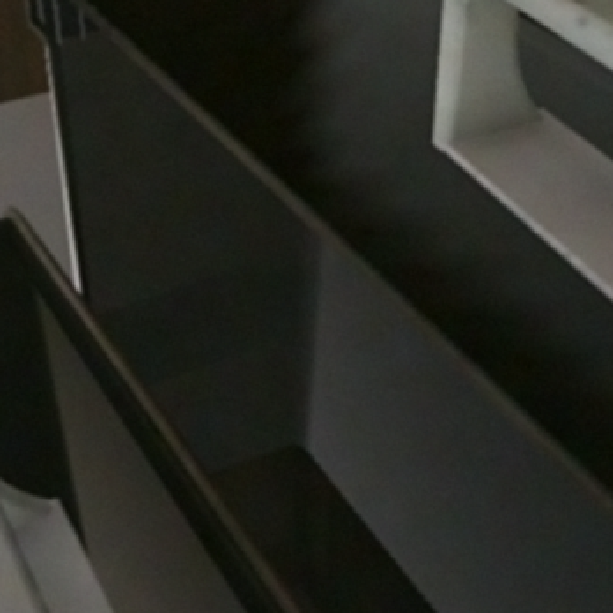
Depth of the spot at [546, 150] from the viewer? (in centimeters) 16.8 cm
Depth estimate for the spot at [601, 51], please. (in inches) 5.0 in
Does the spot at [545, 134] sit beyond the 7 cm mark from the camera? yes
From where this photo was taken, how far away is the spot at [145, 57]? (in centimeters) 19.2 cm
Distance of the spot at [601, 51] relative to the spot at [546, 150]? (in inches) 1.6 in
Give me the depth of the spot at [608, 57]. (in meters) 0.126 m
